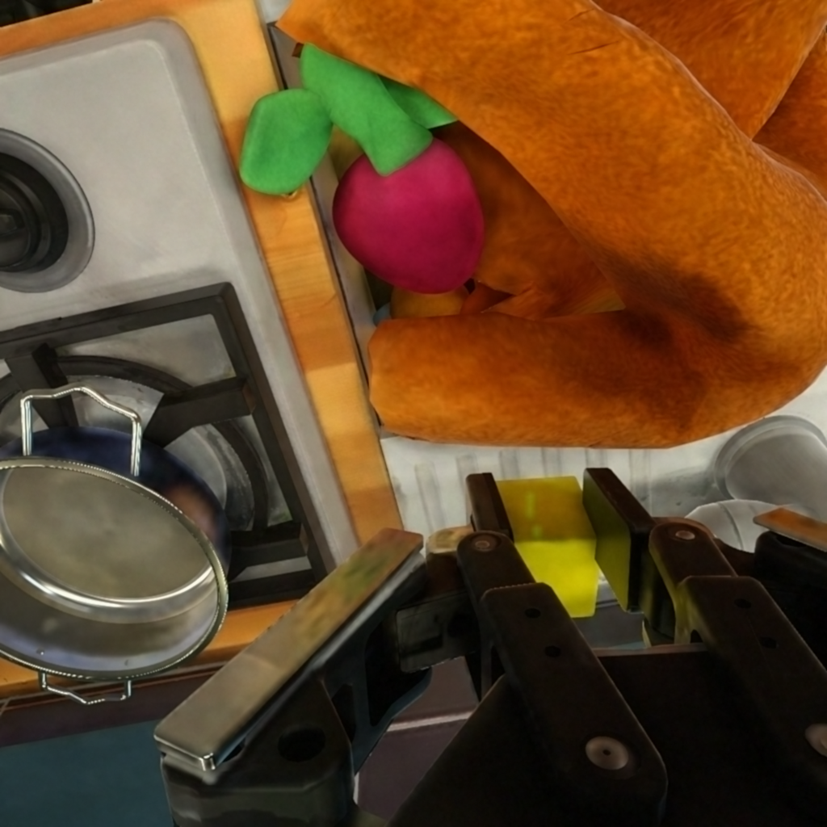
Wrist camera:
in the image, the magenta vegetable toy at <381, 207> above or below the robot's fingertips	above
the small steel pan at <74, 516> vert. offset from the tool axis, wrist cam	3.0 centimetres down
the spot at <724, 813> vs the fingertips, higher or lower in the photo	lower
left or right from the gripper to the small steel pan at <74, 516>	left
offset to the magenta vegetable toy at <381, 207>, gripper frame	4.5 centimetres to the left, 7.9 centimetres up and 7.0 centimetres forward
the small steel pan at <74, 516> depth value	22.5 centimetres
